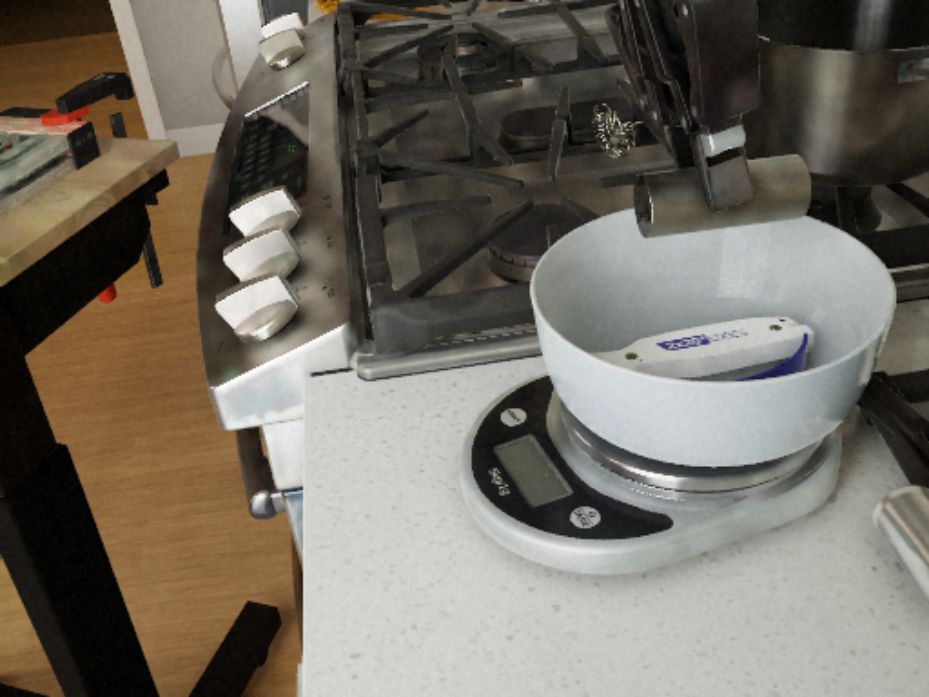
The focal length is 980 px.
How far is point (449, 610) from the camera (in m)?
0.475
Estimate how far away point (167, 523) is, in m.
1.862
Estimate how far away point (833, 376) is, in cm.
43.1
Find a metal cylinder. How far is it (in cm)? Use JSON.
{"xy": [679, 187], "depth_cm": 45.9}
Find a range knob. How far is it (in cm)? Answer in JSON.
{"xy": [269, 293], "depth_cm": 66.0}
